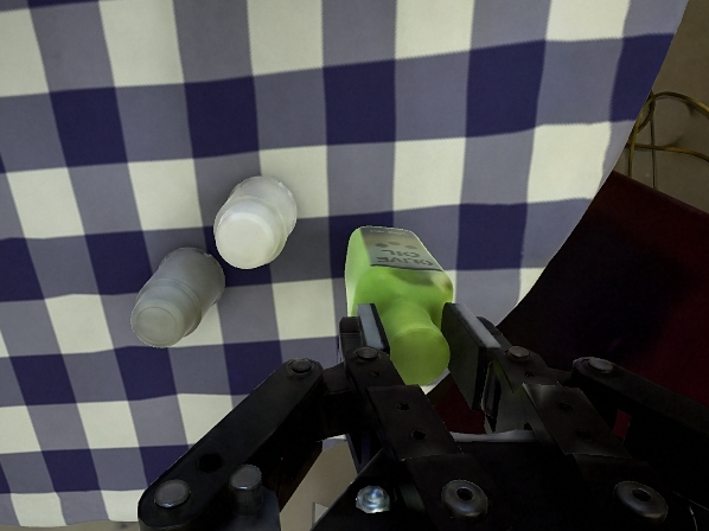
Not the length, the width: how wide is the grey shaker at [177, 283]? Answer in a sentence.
I'd say 3.7 cm.
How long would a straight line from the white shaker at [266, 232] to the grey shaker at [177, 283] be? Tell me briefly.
Just about 6.7 cm.
